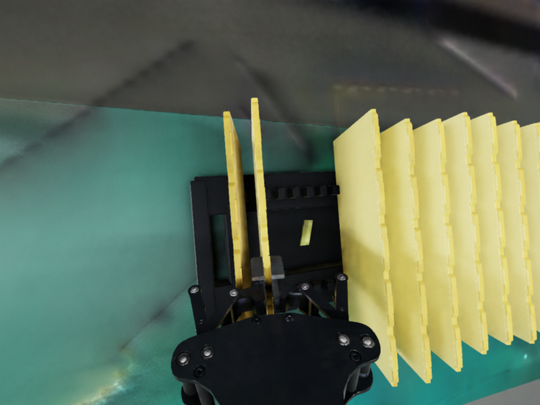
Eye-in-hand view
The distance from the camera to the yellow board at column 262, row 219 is 0.165 m.
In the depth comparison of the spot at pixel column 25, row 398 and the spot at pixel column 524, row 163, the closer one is the spot at pixel column 25, row 398.
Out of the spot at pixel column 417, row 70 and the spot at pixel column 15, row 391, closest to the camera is the spot at pixel column 15, row 391.
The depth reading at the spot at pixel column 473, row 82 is 0.428 m.
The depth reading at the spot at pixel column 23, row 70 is 0.236 m.
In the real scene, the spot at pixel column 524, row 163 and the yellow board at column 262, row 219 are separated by 0.304 m, point to point.
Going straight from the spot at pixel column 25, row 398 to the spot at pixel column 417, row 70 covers 0.595 m.
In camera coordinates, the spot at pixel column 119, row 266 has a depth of 0.256 m.
